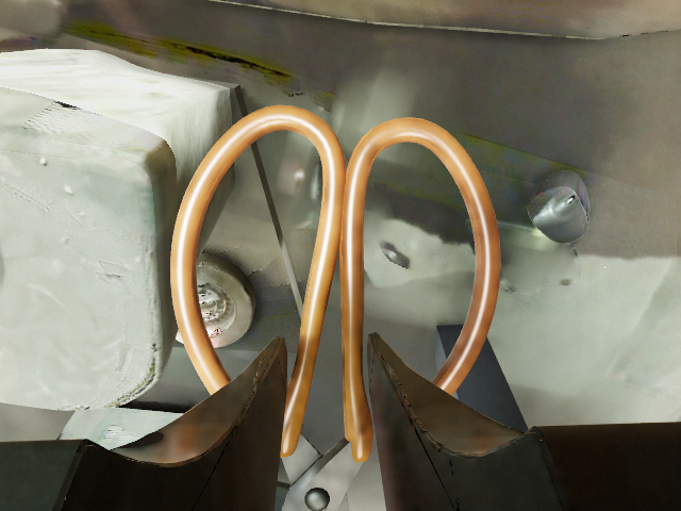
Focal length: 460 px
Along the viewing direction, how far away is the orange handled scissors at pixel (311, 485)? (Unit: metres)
roughly 0.150m
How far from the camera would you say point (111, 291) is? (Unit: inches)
roughly 7.3in
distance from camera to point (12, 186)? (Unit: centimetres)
roughly 16.6cm
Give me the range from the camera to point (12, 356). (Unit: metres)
roughly 0.201m
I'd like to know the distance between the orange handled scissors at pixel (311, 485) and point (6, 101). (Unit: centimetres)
roughly 18.5cm
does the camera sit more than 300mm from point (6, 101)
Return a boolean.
false
